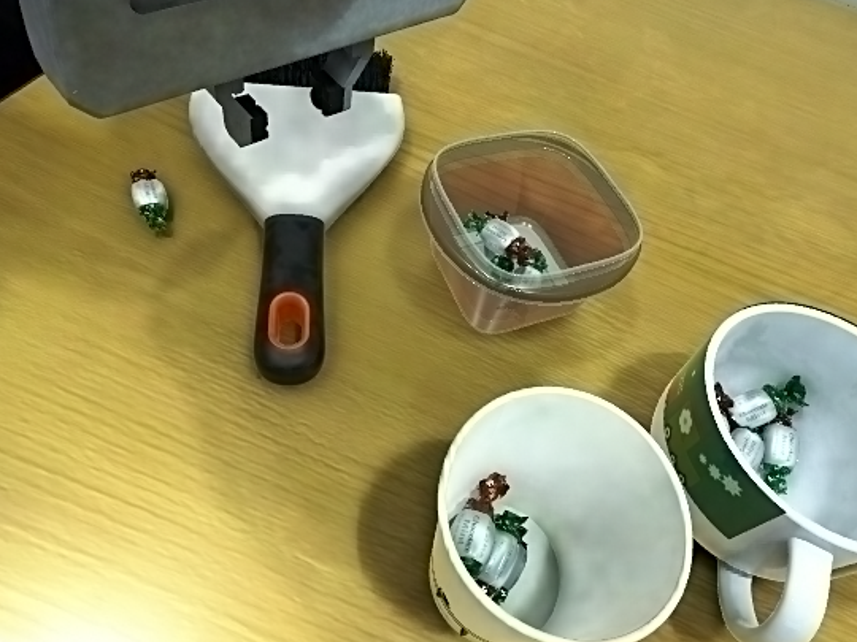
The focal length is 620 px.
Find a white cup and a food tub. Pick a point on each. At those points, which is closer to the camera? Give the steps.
White cup: pixel (587, 569), depth ≈ 27.0 cm
Food tub: pixel (492, 301), depth ≈ 33.2 cm
Compare the depths: 27.0 < 33.2
Closer to the camera: white cup
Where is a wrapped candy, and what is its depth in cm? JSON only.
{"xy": [149, 187], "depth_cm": 38.0}
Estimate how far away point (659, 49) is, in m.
0.617
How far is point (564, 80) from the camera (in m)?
0.556
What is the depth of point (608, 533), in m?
0.259
